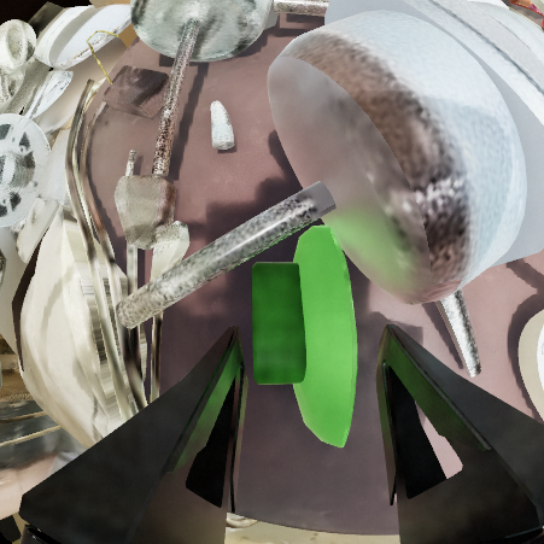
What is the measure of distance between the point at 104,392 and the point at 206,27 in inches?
7.30

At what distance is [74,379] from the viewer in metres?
0.105

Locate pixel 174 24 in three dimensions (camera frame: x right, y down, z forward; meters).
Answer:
(-0.055, -0.130, 0.098)

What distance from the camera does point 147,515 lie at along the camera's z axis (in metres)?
0.026

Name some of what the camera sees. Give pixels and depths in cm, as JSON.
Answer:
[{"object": "small whitish curved cylinder", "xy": [226, 135], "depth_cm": 10.9}, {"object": "silver motor", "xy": [227, 6], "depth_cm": 8.8}]

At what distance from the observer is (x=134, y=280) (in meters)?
0.115

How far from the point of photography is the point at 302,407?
0.295ft

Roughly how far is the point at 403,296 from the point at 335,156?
36 millimetres

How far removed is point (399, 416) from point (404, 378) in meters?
0.018

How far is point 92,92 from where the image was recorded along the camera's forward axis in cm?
15.7

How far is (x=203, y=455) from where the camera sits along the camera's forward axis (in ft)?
0.232

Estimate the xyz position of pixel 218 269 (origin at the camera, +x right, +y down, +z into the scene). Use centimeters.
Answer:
(-1.3, -0.1, 6.6)

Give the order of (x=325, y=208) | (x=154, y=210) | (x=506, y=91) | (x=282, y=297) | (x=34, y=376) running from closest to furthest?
(x=506, y=91)
(x=325, y=208)
(x=282, y=297)
(x=154, y=210)
(x=34, y=376)

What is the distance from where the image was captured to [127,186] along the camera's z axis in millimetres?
119

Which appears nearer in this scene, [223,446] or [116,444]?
[116,444]

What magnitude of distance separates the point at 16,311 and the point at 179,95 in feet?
0.781

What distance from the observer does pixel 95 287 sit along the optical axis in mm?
103

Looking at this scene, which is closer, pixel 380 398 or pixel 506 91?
pixel 506 91
